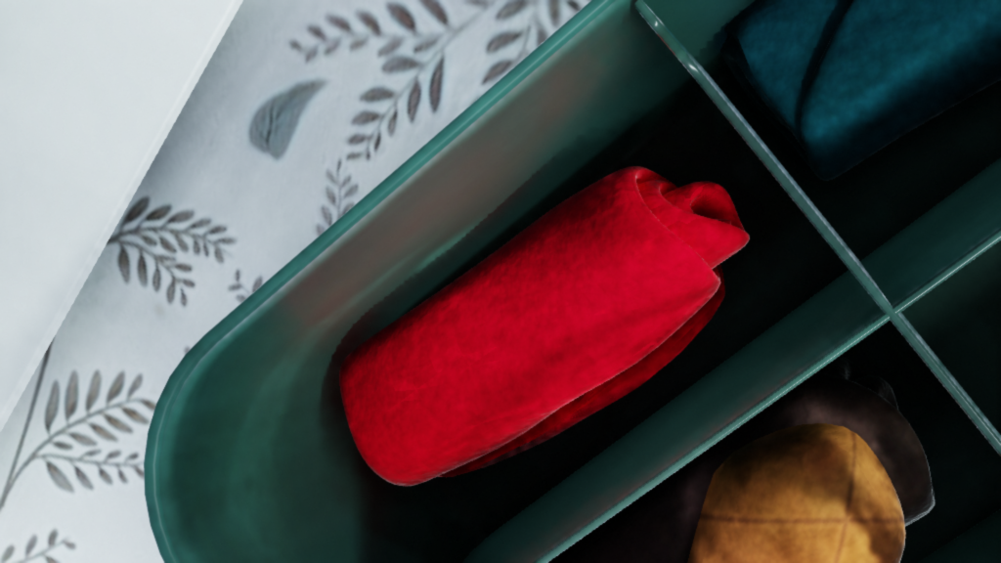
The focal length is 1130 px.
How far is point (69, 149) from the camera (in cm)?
24.1
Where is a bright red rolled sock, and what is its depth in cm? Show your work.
Location: (616, 297)
Opposite edges: (364, 460), (732, 201)
Size in the image = √((732 − 364)² + (460 − 201)²) = 450 px
Real size ≈ 8.7 cm
Distance = focal length × real size ÷ size in the image = 1130 × 8.7 ÷ 450 = 21.8 cm
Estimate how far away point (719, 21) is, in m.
0.212
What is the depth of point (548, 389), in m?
0.208
